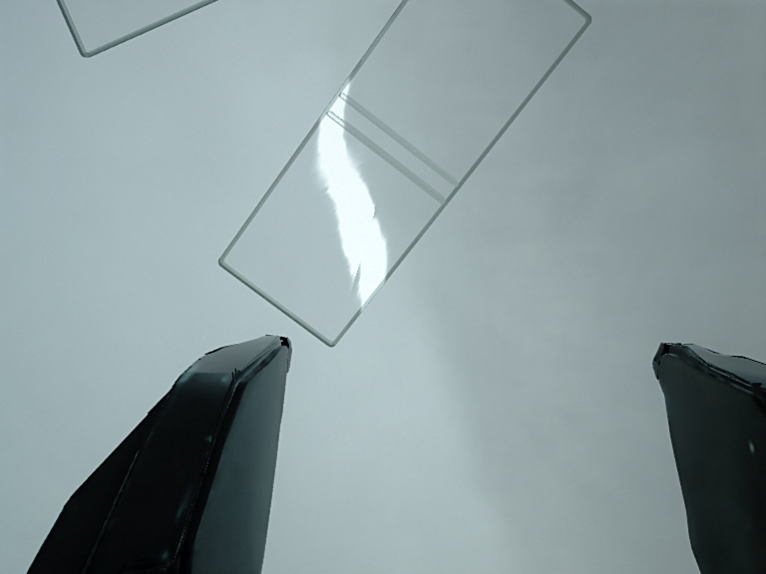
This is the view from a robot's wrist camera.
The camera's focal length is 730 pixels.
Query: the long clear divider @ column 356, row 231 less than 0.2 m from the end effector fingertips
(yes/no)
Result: Yes
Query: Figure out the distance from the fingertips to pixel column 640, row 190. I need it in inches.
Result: About 4.2 in
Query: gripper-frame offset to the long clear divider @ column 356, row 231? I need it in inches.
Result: 1.0 in left, 0.8 in down, 3.4 in forward
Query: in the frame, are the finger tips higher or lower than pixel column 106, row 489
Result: Higher
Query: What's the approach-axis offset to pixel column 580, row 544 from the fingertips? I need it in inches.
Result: About 2.6 in
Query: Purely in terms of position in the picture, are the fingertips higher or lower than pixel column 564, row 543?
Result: Higher
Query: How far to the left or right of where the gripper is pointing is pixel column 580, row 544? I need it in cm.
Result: 4.3 cm right
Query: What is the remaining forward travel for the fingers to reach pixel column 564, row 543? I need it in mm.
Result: About 67 mm
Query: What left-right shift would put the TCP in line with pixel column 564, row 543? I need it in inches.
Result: 1.5 in right
